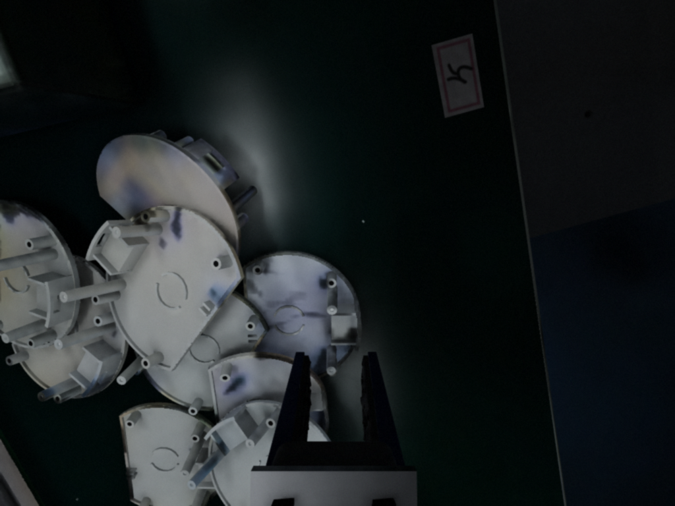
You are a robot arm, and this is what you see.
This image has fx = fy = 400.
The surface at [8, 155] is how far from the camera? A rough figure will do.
8 in, roughly.
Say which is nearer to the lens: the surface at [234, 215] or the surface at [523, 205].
That would be the surface at [234, 215].
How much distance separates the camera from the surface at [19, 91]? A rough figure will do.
Close to 5 in.
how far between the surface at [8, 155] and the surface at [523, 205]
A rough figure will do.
It's about 11 in.
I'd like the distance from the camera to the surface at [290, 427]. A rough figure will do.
I'd say 5 in.
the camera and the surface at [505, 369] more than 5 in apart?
yes
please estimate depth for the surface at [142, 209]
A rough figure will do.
Approximately 8 in.
